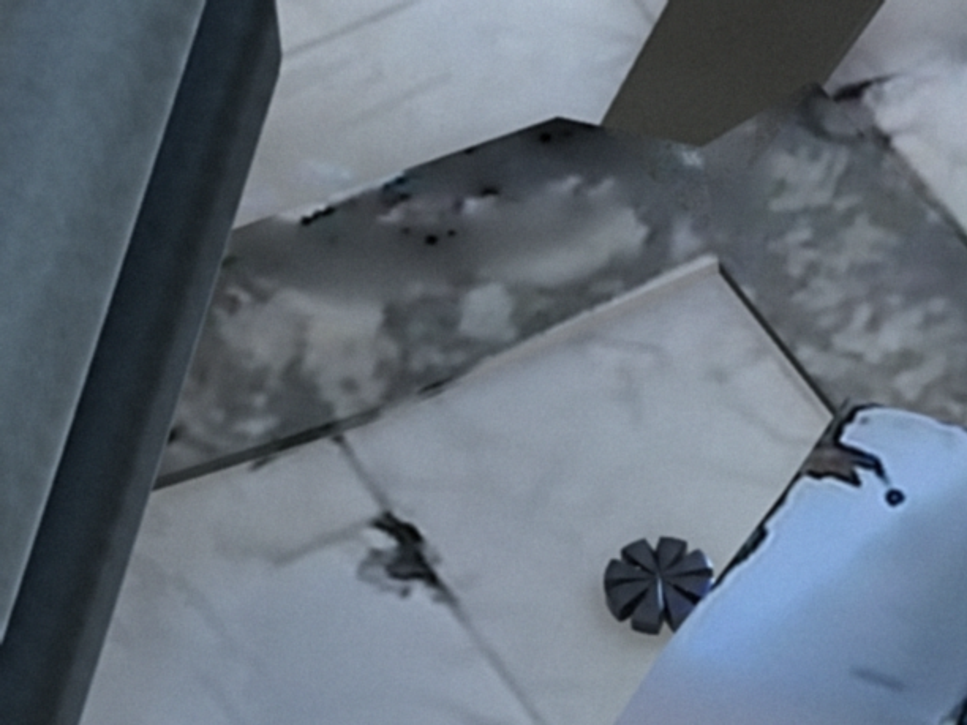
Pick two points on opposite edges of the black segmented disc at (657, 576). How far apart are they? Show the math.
Actual size ≈ 3.3 cm
Opposite edges: (624, 620), (685, 540)
Size in the image = √((685 − 624)² + (620 − 540)²) = 101 px
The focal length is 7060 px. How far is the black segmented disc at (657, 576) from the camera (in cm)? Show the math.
Distance from the camera = focal length × actual size ÷ size in the image = 7060 × 3.3 ÷ 101 = 230.7 cm
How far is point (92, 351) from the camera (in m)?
2.050
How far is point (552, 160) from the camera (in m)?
2.259
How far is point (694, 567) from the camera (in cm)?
216.0
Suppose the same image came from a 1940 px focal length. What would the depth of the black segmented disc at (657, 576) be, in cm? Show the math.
Distance from the camera = focal length × actual size ÷ size in the image = 1940 × 3.3 ÷ 101 = 63.4 cm
